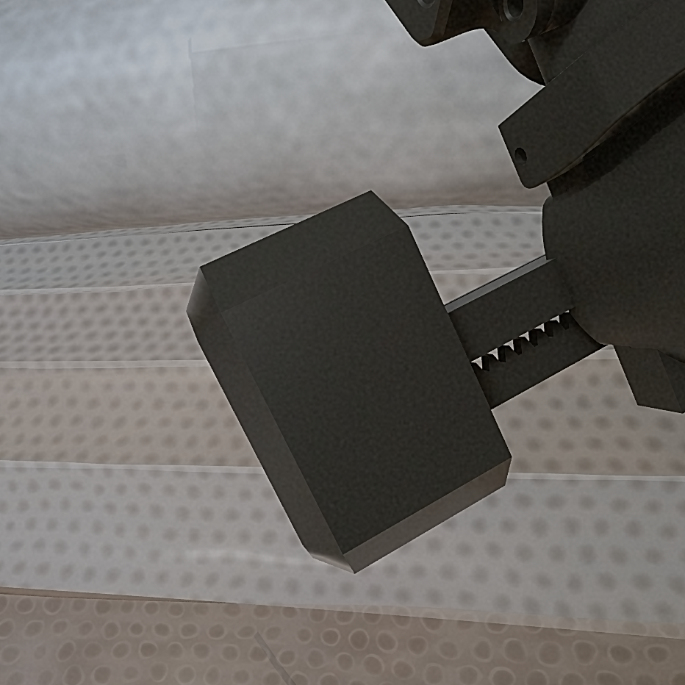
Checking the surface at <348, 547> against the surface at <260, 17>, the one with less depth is the surface at <348, 547>.
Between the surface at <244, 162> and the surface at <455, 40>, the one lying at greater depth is the surface at <244, 162>.
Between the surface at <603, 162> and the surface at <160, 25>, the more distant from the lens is the surface at <160, 25>.
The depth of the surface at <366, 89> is 18.7 centimetres.
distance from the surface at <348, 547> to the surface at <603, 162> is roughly 7.5 centimetres
